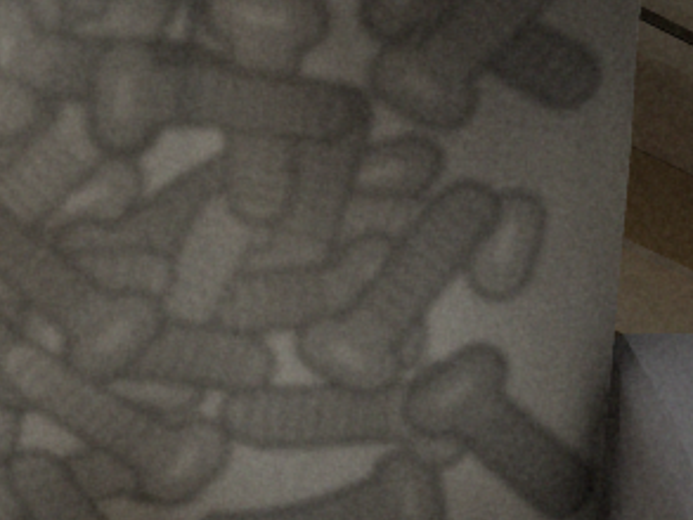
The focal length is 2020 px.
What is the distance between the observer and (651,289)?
0.292 meters

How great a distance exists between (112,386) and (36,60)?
22 millimetres

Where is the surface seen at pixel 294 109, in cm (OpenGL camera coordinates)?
(-0.3, 0.9, -11.9)

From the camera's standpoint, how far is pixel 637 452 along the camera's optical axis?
128 mm

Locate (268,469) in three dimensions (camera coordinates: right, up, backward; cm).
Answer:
(-0.5, -1.3, -12.8)

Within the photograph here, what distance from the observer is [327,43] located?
4.62 inches

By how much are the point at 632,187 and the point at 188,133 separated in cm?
17.1

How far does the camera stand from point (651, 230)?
11.35 inches

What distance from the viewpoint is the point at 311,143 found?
0.120m

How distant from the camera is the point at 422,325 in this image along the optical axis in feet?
0.416

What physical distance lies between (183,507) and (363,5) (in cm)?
3.5

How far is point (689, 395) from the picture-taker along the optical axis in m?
0.128

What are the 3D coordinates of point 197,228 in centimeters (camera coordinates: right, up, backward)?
(-0.9, 0.2, -12.3)

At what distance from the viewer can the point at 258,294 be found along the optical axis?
0.408 feet

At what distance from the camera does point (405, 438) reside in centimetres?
12.9
